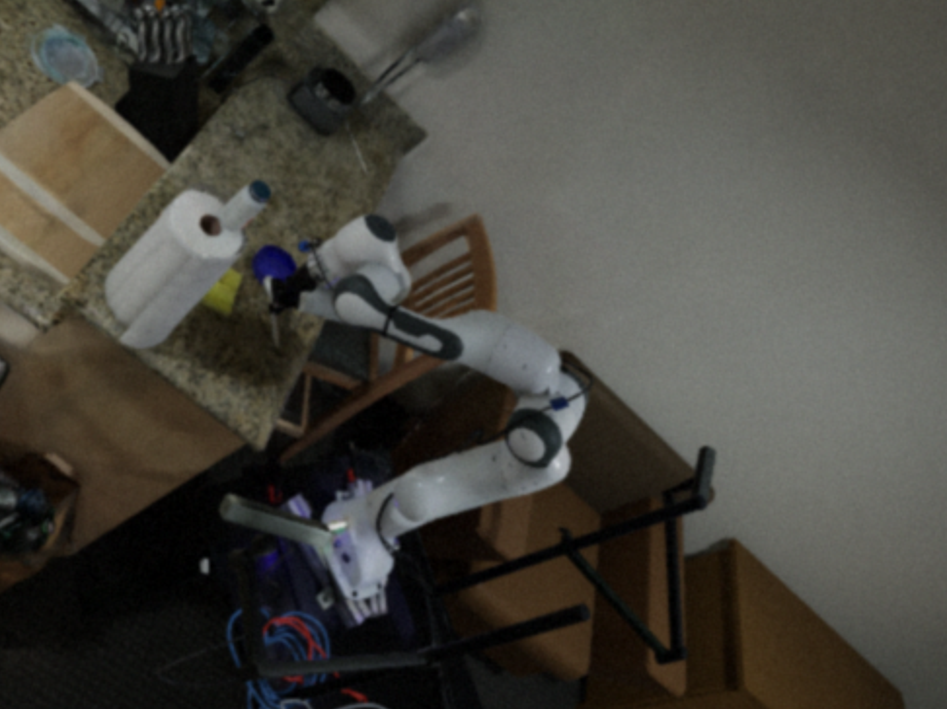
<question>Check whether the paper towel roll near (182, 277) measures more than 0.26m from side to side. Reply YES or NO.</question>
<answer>NO</answer>
